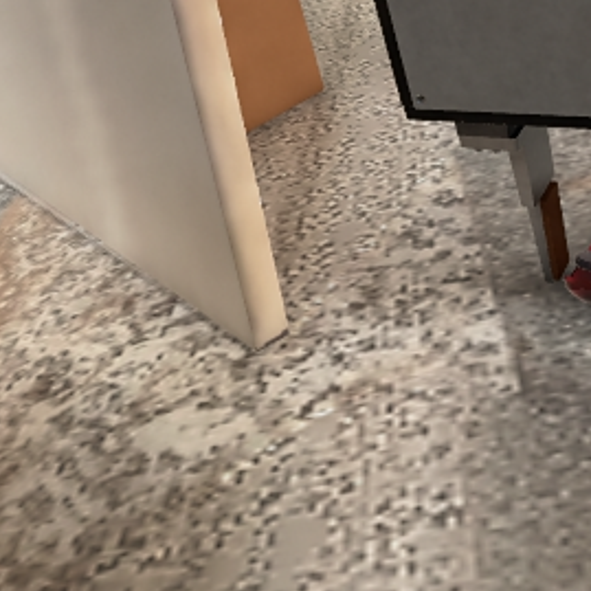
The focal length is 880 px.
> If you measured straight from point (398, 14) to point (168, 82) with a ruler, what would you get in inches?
4.1 in.
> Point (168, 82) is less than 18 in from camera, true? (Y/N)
Y.
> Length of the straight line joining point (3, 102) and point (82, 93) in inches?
6.2 in.
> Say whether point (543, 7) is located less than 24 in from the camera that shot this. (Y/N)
Y.
